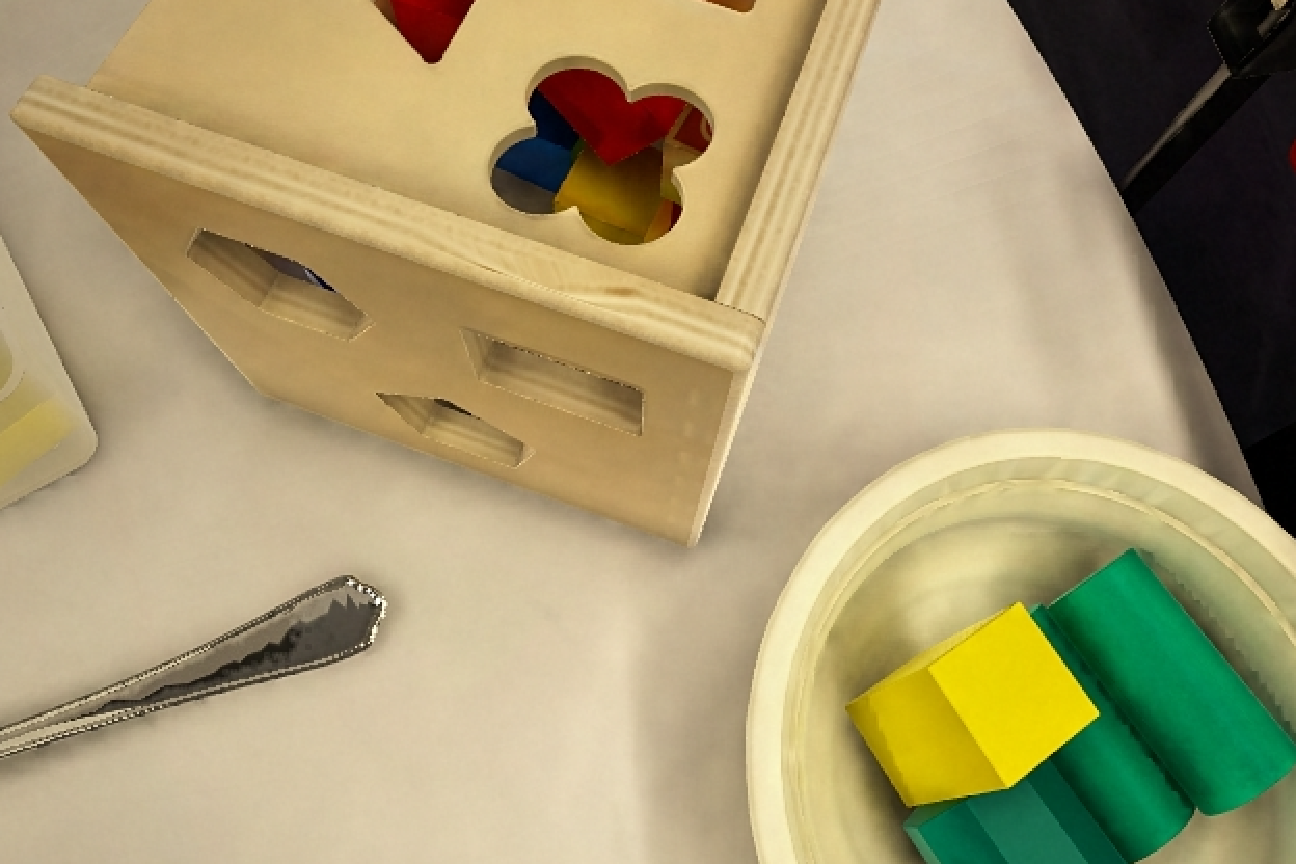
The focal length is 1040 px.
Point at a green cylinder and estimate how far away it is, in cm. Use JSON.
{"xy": [1145, 622], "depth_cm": 25.7}
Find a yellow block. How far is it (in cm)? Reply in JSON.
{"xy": [983, 715], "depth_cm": 22.5}
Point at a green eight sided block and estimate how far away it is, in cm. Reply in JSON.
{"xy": [987, 860], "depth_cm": 23.9}
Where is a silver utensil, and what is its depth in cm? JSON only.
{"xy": [316, 626], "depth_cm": 28.4}
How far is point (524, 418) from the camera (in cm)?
24.2
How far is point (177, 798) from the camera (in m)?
0.27
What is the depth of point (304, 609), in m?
0.29
